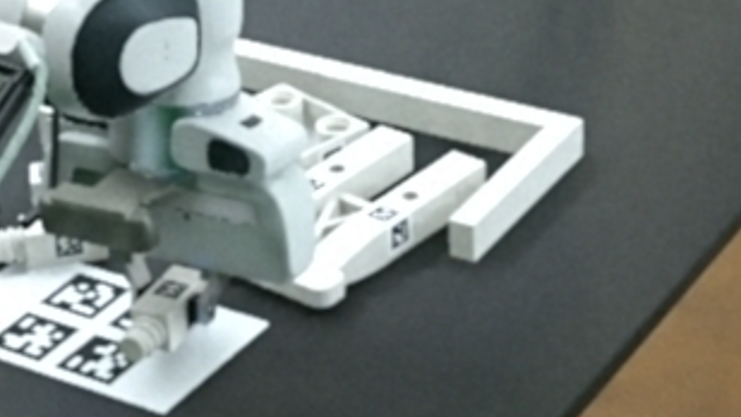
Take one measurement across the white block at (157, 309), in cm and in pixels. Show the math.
Actual size ≈ 4.2 cm
Edge pixels: (142, 294), (185, 337)
Size in pixels = √((185 - 142)² + (337 - 294)²) = 61 px
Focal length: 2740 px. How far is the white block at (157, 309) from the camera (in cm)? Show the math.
Distance = focal length × actual size / size in pixels = 2740 × 4.2 / 61 = 188.7 cm
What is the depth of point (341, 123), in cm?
212.1
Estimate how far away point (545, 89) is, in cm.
221.6
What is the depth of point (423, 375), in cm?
186.0
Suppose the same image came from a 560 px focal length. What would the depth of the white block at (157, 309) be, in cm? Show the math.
Distance = focal length × actual size / size in pixels = 560 × 4.2 / 61 = 38.6 cm
